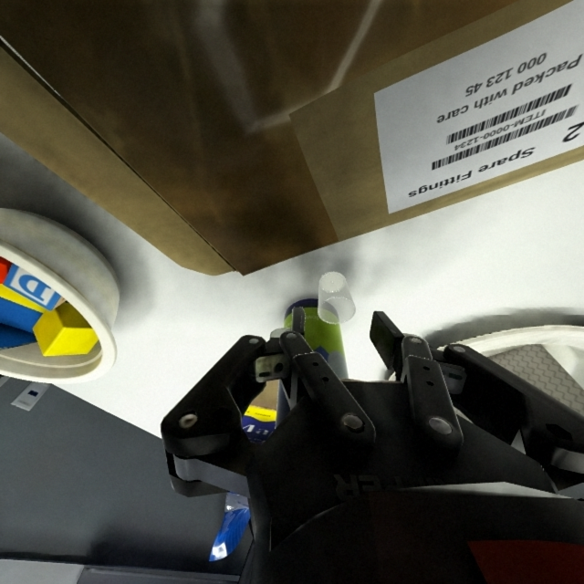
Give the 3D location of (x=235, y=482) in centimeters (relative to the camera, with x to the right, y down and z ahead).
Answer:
(-1.6, 5.4, 6.8)

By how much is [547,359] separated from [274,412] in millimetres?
264

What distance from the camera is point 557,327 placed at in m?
0.20

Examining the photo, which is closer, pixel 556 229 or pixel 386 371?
pixel 556 229

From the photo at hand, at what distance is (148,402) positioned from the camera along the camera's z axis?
13.91 inches

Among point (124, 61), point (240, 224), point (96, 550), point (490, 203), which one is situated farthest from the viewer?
point (96, 550)

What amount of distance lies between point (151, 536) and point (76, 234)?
74.03 inches

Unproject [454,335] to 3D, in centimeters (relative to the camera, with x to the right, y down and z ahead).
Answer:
(16.0, 4.3, 23.4)

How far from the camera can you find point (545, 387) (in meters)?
0.21

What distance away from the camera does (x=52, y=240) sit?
0.15 meters

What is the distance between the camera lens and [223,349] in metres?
0.26

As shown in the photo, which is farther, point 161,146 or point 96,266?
point 96,266

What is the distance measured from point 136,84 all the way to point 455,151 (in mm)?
107

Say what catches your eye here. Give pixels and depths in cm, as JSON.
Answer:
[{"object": "small clear plastic cap", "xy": [332, 301], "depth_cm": 19.7}]

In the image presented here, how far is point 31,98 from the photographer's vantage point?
66 mm

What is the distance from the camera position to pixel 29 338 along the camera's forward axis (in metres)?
0.19

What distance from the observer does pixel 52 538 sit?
3.234ft

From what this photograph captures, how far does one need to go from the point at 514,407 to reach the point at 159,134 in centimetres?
15.5
